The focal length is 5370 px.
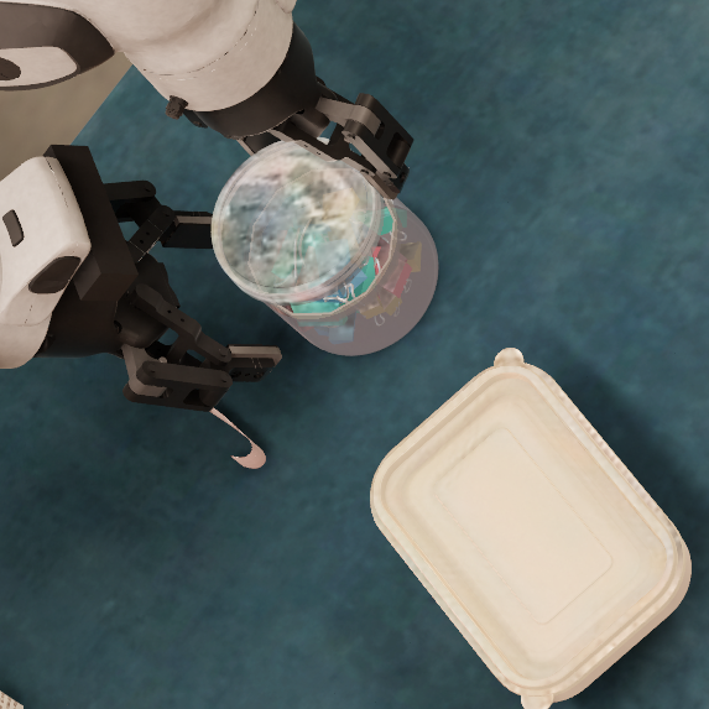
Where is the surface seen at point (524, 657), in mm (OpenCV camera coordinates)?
(93, 167, 2957)

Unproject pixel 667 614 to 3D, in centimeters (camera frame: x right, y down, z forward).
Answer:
(17.1, 14.2, 294.6)

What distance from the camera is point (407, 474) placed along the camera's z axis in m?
3.025

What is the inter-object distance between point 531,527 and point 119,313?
27.1 centimetres

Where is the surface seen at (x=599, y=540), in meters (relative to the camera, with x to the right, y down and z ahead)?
(0.135, 0.102, 2.959)

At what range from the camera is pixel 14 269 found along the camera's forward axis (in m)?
2.974

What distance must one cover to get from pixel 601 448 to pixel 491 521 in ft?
0.241

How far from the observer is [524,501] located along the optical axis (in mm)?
2984

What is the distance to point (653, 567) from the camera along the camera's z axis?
9.660ft

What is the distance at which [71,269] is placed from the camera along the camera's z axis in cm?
297.4

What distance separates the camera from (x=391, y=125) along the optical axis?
9.842 feet

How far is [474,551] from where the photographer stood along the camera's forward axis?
2988 mm

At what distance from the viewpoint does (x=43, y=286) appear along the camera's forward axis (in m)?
2.977

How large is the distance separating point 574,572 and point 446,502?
9.2 cm

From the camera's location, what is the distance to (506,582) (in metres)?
2.971
